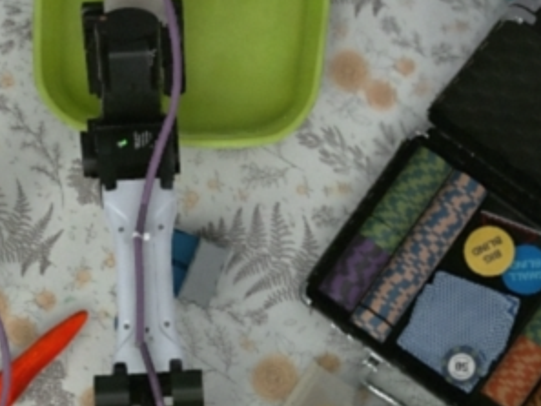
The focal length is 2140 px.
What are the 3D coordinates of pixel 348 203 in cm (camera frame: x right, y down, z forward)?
(7.8, 0.0, 214.0)

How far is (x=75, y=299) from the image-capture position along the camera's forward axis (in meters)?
2.12

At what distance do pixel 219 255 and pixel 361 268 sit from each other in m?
0.14

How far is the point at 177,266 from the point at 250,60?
219 mm

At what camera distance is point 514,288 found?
6.997ft

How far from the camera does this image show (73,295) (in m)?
2.12

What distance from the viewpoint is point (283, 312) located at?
2.13m

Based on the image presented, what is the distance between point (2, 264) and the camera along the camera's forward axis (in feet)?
6.95

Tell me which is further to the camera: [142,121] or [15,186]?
[15,186]

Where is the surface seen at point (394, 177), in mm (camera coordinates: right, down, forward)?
(122, -25, 2122)

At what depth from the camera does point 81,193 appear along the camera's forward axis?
2.13m

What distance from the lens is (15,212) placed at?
6.960 ft

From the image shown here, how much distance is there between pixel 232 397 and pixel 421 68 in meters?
0.38

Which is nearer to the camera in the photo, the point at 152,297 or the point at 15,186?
the point at 152,297

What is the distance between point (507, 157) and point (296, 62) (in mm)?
229

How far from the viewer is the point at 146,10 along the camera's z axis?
1911mm

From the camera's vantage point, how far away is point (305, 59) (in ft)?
6.94

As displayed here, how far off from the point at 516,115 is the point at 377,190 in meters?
0.16

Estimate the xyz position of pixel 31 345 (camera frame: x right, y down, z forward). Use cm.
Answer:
(-23.4, 13.9, 209.8)

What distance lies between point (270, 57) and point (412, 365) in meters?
0.34
